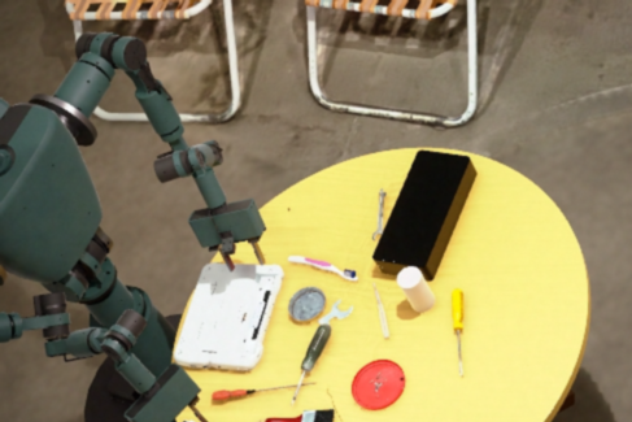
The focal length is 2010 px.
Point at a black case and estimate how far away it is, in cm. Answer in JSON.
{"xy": [419, 233], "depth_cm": 442.0}
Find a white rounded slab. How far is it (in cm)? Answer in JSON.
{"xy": [222, 303], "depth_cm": 453.4}
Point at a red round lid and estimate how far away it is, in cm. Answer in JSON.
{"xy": [366, 388], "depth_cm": 430.9}
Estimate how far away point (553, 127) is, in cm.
552.2
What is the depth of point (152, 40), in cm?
621.9
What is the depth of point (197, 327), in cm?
451.7
